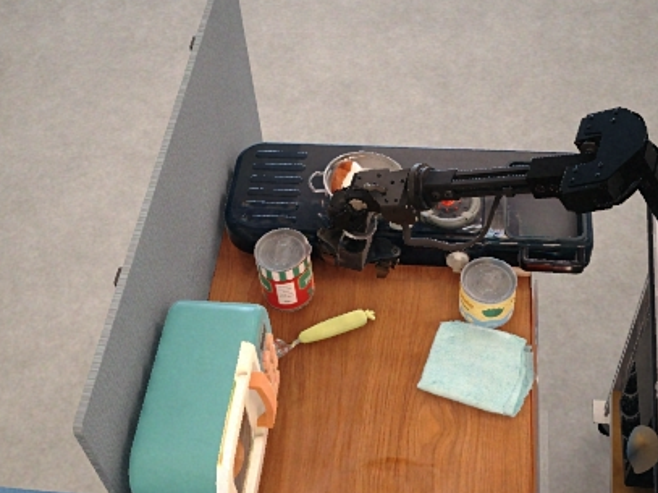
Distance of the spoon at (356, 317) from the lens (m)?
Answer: 1.164 metres from the camera.
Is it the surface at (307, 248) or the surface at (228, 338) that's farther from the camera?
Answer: The surface at (307, 248), by depth.
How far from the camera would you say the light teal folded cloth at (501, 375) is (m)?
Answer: 1.109 metres from the camera.
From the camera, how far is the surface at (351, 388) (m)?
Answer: Estimated at 1.120 metres.
